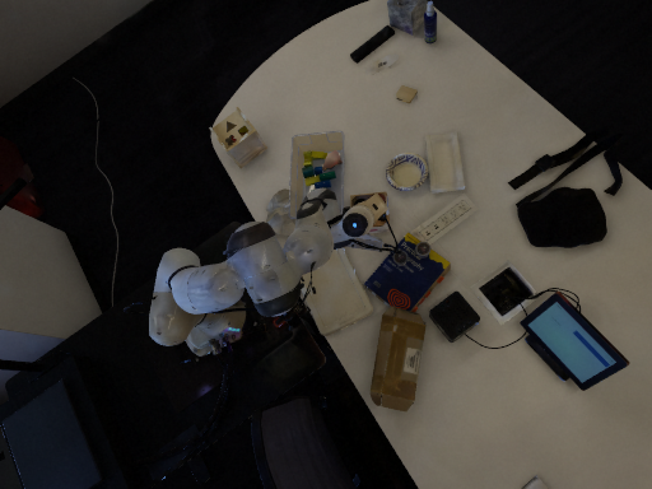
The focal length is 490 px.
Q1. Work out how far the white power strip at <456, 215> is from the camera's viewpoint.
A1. 1.73 m

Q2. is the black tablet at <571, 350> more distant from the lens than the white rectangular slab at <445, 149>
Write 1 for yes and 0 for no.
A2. 0

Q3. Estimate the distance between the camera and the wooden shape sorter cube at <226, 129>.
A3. 1.90 m

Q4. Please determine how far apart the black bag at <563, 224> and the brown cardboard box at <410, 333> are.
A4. 0.61 m

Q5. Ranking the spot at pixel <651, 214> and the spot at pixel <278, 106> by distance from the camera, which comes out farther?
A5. the spot at pixel <278, 106>

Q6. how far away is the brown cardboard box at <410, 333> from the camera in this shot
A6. 1.58 m

